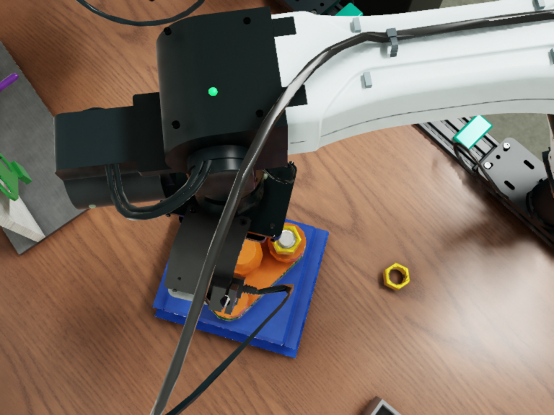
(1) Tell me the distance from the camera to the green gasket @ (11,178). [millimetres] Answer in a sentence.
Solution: From where the picture was taken, the green gasket @ (11,178) is about 612mm away.
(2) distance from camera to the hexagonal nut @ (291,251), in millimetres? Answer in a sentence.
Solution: From the viewpoint of this photo, the hexagonal nut @ (291,251) is 574mm away.
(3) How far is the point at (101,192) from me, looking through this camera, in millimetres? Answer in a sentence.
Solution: The depth of the point at (101,192) is 330mm.
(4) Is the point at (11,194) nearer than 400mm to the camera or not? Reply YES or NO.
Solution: NO.
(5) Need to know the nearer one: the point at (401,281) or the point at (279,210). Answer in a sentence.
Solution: In this photo, of the point at (401,281) and the point at (279,210), the one closer to the camera is the point at (279,210).
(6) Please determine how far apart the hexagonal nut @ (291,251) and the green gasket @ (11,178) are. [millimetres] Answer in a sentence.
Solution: The segment joining the hexagonal nut @ (291,251) and the green gasket @ (11,178) has a length of 336mm.
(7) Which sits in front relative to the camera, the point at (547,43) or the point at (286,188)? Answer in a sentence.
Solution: Between the point at (547,43) and the point at (286,188), the one closer to the camera is the point at (547,43).
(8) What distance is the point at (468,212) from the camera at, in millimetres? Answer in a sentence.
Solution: The camera depth at the point at (468,212) is 705mm.
